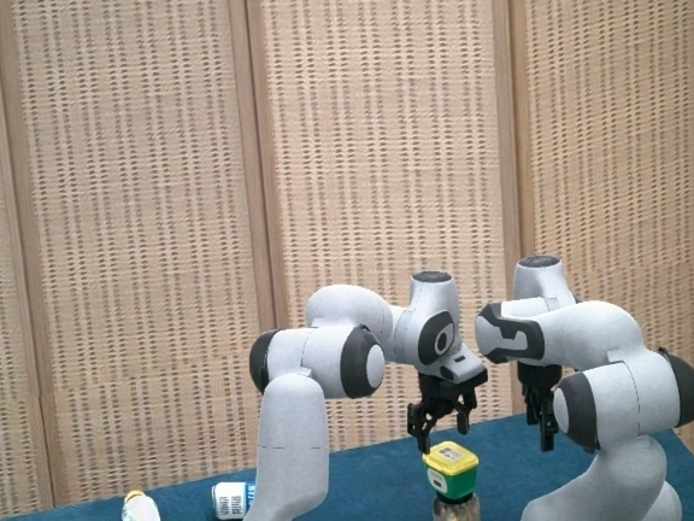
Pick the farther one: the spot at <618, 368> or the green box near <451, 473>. The green box near <451, 473>
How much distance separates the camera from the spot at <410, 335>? Around 4.25 metres
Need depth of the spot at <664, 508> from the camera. Around 3.92 metres
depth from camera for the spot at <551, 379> Around 4.17 metres
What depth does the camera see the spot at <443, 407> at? Around 4.42 metres
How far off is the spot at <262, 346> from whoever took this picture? Around 3.93 metres
